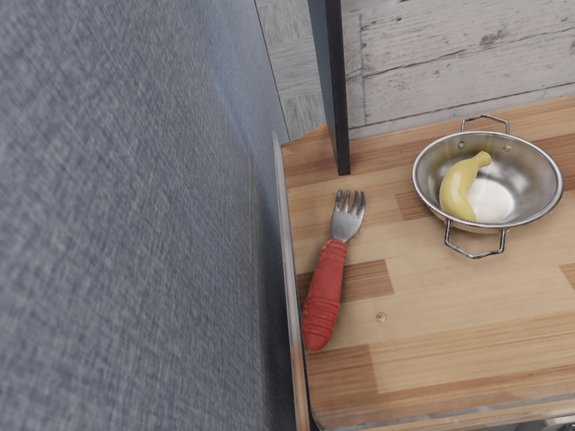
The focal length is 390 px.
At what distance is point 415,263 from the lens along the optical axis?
0.276 meters

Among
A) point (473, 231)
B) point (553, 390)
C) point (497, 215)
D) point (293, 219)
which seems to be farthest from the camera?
point (293, 219)

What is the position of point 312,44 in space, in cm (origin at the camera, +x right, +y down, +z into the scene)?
(12.1, -80.0, 180.0)

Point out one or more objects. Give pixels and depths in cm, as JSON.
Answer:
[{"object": "yellow banana", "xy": [456, 180], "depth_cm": 28.7}, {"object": "fork", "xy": [319, 310], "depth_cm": 25.2}, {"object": "silver wok", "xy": [514, 199], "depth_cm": 29.0}]

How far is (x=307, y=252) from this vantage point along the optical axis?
302mm

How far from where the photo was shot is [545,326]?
231 millimetres

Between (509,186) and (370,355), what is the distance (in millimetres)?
173

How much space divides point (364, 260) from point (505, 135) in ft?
0.484

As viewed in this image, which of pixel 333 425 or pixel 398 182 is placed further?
pixel 398 182

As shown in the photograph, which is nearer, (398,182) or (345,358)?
(345,358)

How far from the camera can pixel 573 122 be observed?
1.094 ft

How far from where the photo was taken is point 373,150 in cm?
36.2

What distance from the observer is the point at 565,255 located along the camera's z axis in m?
0.257

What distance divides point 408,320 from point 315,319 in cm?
6.1

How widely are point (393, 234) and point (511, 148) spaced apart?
0.374ft

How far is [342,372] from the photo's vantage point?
0.238m

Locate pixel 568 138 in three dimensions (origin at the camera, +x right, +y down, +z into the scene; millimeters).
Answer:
(239, -65, 323)

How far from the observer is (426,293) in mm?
260
